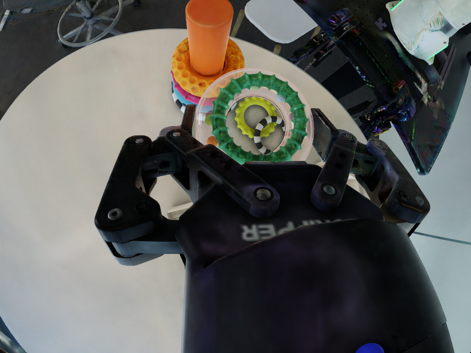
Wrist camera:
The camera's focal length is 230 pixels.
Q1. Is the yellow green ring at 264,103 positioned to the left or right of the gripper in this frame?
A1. Right.

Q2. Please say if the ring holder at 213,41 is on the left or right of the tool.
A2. Left.

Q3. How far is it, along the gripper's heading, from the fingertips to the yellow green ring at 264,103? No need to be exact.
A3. About 17 cm.

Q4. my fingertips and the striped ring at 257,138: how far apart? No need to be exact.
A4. About 17 cm.

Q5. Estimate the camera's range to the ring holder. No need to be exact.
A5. About 19 cm.

